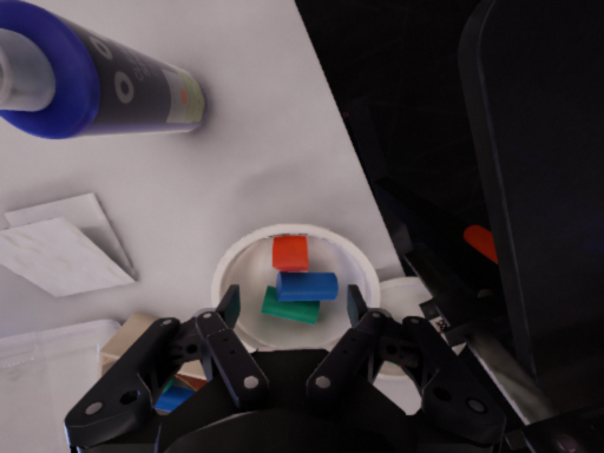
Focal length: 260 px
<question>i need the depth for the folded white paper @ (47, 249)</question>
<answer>Roughly 10.0 in.</answer>
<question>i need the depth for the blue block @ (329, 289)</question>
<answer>Roughly 10.3 in.</answer>
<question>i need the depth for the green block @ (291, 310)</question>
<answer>Roughly 10.6 in.</answer>
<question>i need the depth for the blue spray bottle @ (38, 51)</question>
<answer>Roughly 3.9 in.</answer>
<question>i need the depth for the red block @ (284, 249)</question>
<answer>Roughly 8.5 in.</answer>
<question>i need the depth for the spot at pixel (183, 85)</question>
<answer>Roughly 7.4 in.</answer>
